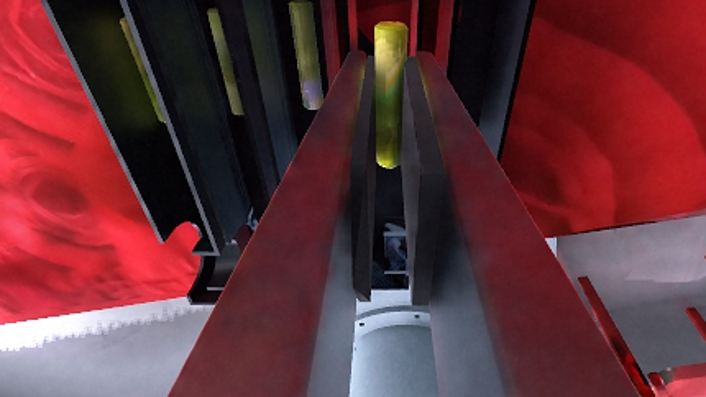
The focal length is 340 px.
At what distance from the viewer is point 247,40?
9.8 centimetres

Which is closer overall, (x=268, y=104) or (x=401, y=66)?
(x=401, y=66)

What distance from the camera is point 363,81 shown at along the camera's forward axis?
6.8 centimetres

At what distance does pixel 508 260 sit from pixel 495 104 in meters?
0.10

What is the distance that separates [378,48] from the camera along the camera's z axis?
7.6 cm

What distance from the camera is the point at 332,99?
58 millimetres

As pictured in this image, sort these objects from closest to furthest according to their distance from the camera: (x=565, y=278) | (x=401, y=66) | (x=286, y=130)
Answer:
(x=565, y=278) → (x=401, y=66) → (x=286, y=130)

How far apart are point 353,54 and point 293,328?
0.227 ft

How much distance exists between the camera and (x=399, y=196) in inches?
6.39

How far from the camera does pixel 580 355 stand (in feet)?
0.07

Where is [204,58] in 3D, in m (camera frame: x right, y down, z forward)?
(-0.052, -0.050, 0.126)

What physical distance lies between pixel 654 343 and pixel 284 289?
1.66 metres

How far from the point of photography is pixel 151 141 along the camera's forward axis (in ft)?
0.47

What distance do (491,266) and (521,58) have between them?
0.09 meters

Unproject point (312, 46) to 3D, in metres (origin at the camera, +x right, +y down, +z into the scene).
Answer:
(-0.013, -0.053, 0.118)

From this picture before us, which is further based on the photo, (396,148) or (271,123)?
(271,123)

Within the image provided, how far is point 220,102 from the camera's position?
139mm
